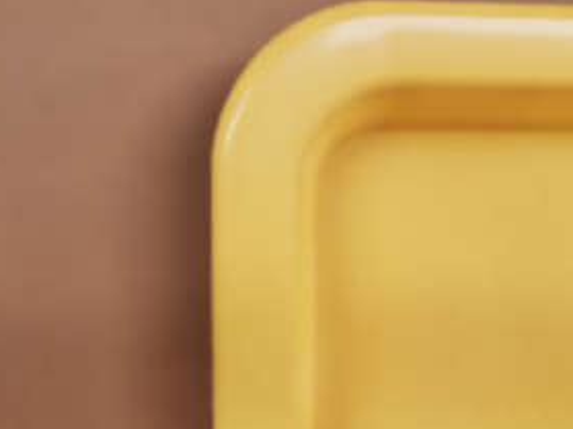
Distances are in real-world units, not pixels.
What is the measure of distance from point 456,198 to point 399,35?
0.169 ft

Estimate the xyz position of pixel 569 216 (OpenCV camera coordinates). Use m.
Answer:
(0.074, 0.001, 0.181)

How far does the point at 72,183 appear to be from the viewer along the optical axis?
0.559 ft

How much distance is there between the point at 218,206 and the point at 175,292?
0.140ft

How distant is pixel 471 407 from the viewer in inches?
7.14

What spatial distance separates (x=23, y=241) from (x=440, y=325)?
0.107 m

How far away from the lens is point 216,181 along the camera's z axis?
14.1 cm

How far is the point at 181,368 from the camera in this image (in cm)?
17.7

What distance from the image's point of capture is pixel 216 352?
0.144m

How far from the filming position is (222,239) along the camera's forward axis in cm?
14.1

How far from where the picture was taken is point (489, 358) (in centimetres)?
18.1

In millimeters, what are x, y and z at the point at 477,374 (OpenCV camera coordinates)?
(50, 42, 181)

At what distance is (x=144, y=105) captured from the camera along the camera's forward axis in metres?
0.171

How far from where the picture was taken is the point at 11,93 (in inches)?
6.57

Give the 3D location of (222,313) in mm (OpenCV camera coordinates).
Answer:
(-13, 20, 143)

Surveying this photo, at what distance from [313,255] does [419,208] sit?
0.031 m
